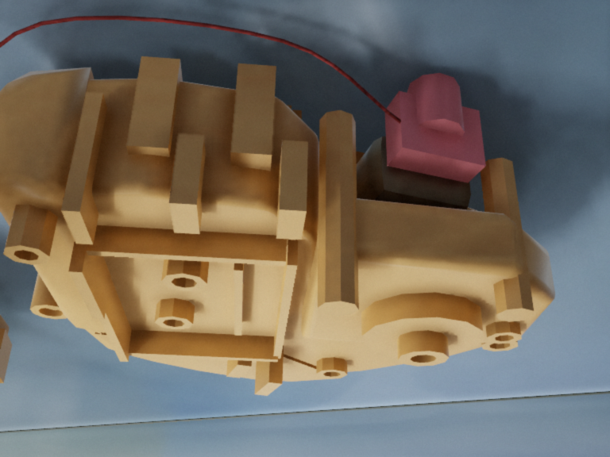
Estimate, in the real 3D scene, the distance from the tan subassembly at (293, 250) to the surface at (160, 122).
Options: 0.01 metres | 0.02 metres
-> 0.02 metres
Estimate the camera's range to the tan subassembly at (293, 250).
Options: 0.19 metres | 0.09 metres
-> 0.09 metres
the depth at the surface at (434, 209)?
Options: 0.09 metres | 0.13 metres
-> 0.09 metres
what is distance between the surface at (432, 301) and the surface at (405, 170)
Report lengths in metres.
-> 0.02 metres
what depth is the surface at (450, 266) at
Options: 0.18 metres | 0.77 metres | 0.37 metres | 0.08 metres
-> 0.08 metres
